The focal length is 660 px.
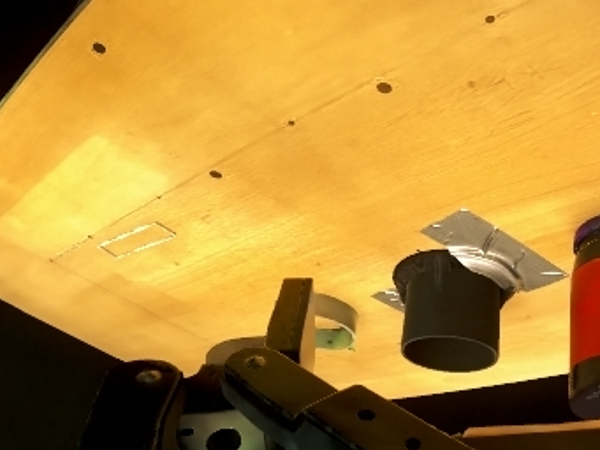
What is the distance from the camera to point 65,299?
30.30 inches

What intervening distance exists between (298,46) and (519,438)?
29.1 cm

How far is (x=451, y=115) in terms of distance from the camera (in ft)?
1.217

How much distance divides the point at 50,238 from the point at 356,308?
311 mm

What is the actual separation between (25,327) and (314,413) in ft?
3.164

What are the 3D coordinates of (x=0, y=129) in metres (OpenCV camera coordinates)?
(-0.236, -0.075, 0.478)

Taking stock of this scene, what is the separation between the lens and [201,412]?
10.9 centimetres

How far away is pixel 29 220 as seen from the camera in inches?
23.79

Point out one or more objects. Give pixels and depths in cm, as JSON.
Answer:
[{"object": "tape roll", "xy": [331, 336], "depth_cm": 66.2}, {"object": "black round holder", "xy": [444, 329], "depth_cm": 47.4}]

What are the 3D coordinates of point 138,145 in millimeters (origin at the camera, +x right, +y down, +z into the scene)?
(-116, -57, 460)

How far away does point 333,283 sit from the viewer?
0.583 meters

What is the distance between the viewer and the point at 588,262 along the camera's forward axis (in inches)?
15.91

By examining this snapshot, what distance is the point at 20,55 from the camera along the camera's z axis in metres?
1.129

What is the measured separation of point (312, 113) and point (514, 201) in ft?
0.494

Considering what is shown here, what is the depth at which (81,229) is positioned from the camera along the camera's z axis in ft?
1.952
